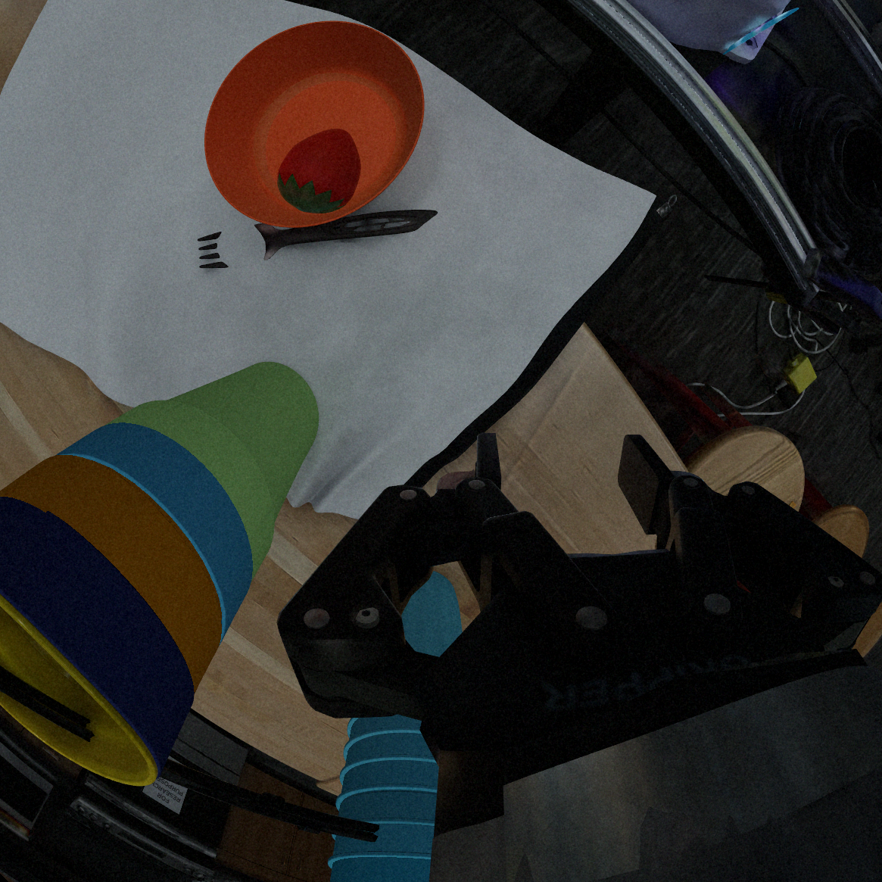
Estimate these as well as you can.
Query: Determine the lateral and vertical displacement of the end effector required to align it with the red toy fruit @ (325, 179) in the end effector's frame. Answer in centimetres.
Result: left 10.7 cm, up 11.5 cm
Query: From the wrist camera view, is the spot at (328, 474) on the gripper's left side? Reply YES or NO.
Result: YES
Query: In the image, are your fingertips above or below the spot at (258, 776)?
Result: above
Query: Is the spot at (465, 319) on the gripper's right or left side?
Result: left
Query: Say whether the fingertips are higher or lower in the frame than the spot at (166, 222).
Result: lower
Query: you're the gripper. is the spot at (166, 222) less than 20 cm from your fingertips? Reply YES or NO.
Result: NO
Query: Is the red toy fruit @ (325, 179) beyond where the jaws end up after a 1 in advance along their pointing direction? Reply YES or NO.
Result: YES
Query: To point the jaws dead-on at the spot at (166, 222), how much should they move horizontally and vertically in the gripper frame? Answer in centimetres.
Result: left 23.2 cm, up 11.2 cm
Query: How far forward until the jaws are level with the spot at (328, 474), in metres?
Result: 0.097 m
